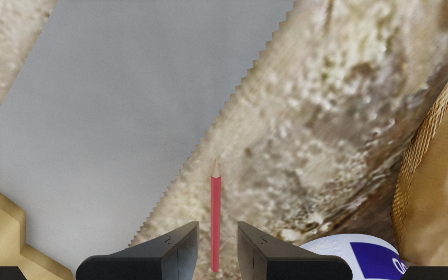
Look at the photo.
From the hand camera's perspective, the red pencil is offset from the gripper centerline by 4.6 centimeters down.
The horizontal and vertical correction to target the surface at <399, 190> is 10.6 centimeters right and 1.3 centimeters up.
The surface at <110, 238> is positioned to the gripper's left.
The surface at <366, 271> sits 10.0 centimeters from the gripper's fingertips.
